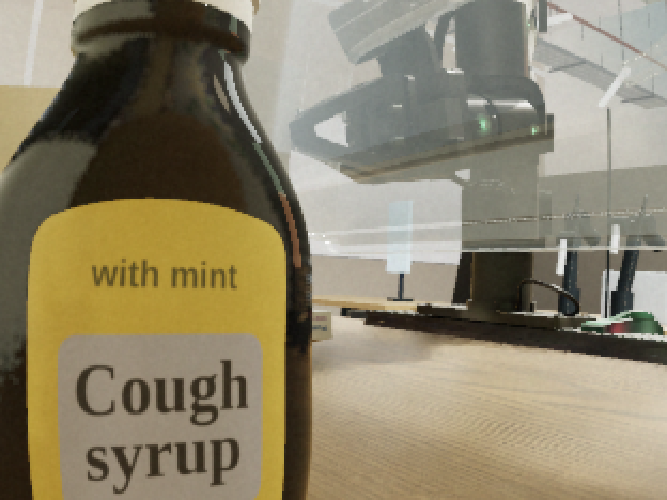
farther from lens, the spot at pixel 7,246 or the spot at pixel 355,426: the spot at pixel 355,426
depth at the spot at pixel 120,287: 7.9 cm
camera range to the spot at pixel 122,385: 7.8 cm
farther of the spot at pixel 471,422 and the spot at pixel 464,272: the spot at pixel 464,272
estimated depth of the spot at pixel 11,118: 90.6 cm
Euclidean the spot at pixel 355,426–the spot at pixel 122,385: 16.0 cm
